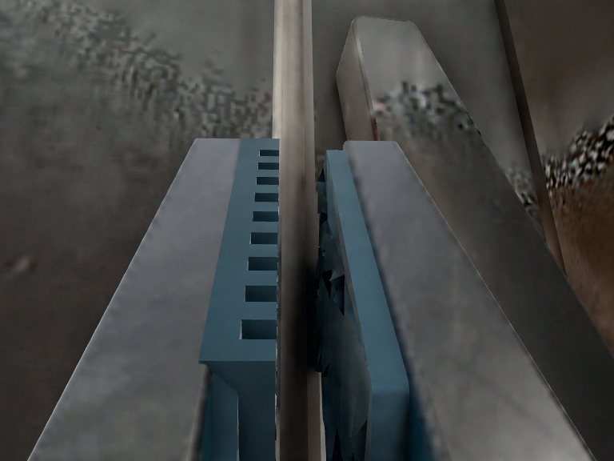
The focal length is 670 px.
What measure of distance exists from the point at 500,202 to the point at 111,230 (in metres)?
0.082

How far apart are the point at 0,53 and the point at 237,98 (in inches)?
2.13

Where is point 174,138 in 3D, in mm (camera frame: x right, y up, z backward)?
(-30, 21, -153)

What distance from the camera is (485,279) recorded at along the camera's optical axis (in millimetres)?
132

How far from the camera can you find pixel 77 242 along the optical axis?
138 mm

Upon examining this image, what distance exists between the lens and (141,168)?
0.486ft

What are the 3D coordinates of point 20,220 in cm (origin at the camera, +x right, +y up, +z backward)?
(-5.9, 0.2, -13.7)

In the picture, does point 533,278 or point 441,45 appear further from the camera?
point 441,45

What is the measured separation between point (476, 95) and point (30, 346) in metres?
0.126

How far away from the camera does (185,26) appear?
0.166 m

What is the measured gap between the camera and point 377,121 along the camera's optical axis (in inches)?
5.62

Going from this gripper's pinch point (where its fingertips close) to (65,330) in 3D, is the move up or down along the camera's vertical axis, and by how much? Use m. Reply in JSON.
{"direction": "down", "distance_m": 0.018}

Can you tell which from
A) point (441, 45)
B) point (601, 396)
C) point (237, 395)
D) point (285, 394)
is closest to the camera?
point (237, 395)

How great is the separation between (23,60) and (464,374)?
5.72 inches

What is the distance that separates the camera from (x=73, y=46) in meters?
0.156

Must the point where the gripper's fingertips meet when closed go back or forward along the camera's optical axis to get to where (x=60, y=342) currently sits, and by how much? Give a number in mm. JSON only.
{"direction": "forward", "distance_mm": 54}

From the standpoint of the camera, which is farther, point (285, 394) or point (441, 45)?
point (441, 45)

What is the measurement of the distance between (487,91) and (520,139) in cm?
1.6

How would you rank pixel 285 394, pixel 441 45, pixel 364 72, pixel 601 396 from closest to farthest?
1. pixel 285 394
2. pixel 601 396
3. pixel 364 72
4. pixel 441 45

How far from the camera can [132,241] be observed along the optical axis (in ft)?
0.463

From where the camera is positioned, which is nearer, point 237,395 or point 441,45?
point 237,395

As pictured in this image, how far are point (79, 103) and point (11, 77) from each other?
0.016 meters

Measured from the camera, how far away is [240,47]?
0.167 metres

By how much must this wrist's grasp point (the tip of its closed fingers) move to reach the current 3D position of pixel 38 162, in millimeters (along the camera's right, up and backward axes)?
(-56, 16, -67)

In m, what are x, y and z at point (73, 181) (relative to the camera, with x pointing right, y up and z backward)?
(-0.050, 0.011, -0.143)

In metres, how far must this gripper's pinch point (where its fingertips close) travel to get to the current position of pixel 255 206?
0.023

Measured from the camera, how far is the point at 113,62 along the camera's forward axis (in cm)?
15.7
